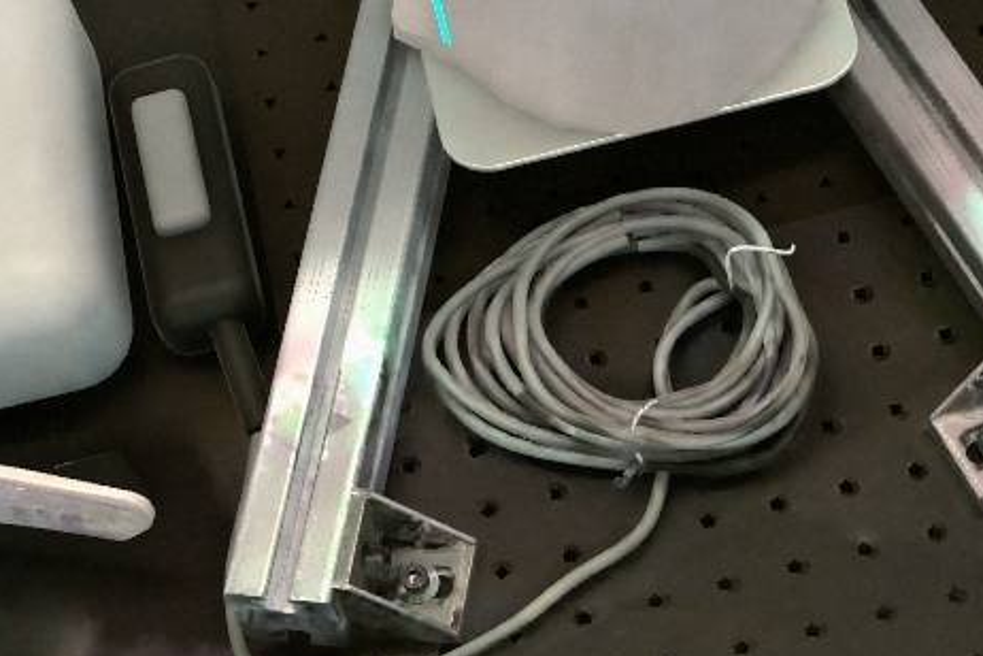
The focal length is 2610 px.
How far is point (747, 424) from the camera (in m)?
0.913
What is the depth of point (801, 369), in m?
0.918
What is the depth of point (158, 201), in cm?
99.5
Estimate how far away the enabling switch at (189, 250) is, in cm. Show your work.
Physical size ~ 4.4 cm
Edges: (140, 261), (250, 237)
Apparent size = sqrt((250 - 140)**2 + (261 - 237)**2) = 113 px
Depth = focal length * physical size / apparent size = 2610 * 4.4 / 113 = 101.6 cm
